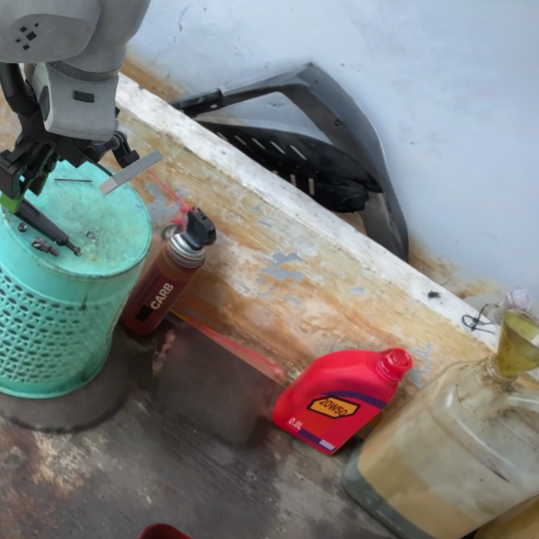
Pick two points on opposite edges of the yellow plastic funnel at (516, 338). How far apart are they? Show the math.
Physical size ≈ 8.0 cm
Edge pixels: (516, 308), (516, 375)
Apparent size = 375 - 308 = 67 px
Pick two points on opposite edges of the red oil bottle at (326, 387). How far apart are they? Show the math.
Physical size ≈ 11.4 cm
Edge pixels: (306, 367), (364, 424)
Apparent size = √((364 - 306)² + (424 - 367)²) = 81 px
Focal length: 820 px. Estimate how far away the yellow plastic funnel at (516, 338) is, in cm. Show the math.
Distance from the camera = focal length × physical size / apparent size = 820 × 8.0 / 67 = 97.9 cm
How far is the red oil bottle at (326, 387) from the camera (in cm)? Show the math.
Distance from the camera = focal length × physical size / apparent size = 820 × 11.4 / 81 = 115.4 cm
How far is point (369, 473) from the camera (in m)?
1.16
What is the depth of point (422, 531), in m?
1.17
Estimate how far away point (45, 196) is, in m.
0.99
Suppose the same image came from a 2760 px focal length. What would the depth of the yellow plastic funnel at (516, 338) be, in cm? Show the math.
Distance from the camera = focal length × physical size / apparent size = 2760 × 8.0 / 67 = 329.6 cm
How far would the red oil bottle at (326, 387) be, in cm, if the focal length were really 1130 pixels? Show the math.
Distance from the camera = focal length × physical size / apparent size = 1130 × 11.4 / 81 = 159.0 cm
